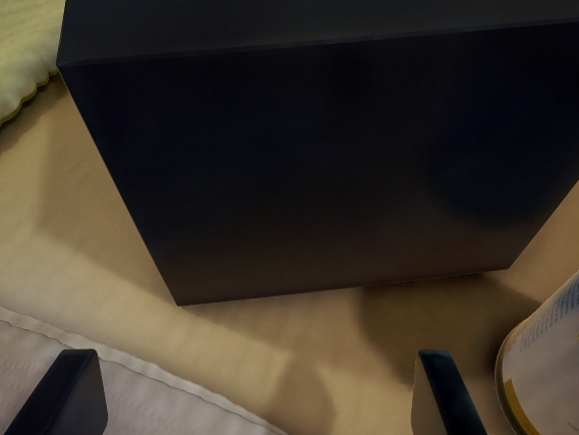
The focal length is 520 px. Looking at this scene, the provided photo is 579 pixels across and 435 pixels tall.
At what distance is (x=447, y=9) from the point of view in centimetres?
9.5

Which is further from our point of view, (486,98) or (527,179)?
(527,179)

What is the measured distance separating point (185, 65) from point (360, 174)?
0.051m

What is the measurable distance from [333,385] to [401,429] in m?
0.024

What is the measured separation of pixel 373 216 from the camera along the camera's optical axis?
14.2 centimetres

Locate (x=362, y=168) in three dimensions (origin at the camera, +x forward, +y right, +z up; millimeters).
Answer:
(123, 17, 12)

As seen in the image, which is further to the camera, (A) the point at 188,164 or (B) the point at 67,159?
(B) the point at 67,159

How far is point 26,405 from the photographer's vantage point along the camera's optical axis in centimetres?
9.6

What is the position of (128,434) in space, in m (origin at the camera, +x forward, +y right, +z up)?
(0.151, -0.047, -0.063)

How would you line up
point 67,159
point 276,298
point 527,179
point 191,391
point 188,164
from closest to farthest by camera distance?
point 188,164
point 527,179
point 191,391
point 276,298
point 67,159

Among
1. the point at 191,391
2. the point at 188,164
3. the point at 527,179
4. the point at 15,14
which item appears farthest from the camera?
the point at 15,14

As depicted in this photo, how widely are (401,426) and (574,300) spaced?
6.8 cm

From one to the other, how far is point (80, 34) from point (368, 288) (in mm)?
127

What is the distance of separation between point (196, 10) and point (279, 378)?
11.7cm

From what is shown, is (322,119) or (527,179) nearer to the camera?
(322,119)

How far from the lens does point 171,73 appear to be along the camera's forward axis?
0.093m

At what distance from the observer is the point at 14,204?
20.5 centimetres

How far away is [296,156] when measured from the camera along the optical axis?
116 millimetres

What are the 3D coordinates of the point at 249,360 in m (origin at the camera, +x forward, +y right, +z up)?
(0.171, -0.013, -0.047)

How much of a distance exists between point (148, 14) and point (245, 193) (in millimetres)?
46

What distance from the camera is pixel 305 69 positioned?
9.5 cm

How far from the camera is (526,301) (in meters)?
0.181

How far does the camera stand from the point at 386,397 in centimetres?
16.5
